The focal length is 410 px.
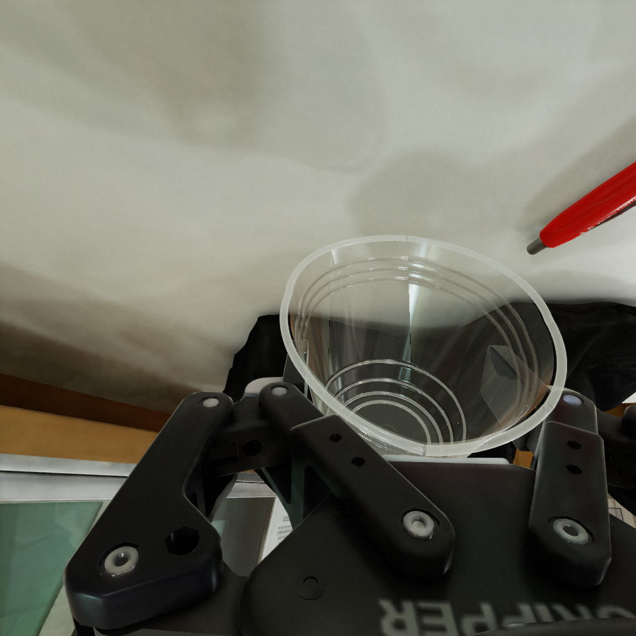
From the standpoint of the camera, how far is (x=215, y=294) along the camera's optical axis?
0.872 ft

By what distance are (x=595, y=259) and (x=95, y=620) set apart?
25.3 centimetres

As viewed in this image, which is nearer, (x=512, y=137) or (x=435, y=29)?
(x=435, y=29)

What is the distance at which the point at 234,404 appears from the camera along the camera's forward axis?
12.0cm

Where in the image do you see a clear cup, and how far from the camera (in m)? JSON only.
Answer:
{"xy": [436, 327], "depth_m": 0.179}

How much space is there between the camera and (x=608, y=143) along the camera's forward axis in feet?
0.48

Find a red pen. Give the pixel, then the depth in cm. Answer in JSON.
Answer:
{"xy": [613, 197], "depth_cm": 15.8}

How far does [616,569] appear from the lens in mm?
70

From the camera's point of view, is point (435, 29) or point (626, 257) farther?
point (626, 257)

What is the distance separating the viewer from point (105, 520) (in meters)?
0.07

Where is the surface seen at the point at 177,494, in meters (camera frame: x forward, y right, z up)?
(0.080, -0.028, -0.034)

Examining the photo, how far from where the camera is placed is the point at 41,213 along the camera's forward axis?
0.625ft

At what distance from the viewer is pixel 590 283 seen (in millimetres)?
244

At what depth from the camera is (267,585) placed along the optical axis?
2.59 inches

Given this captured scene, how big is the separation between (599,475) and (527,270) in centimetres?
17.2

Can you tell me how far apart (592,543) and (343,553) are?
0.04 meters

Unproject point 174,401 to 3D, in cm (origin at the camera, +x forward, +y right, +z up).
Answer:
(59.2, -20.8, -12.1)

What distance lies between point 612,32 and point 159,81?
13.1 cm

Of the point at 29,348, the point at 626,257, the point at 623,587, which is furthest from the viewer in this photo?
the point at 29,348
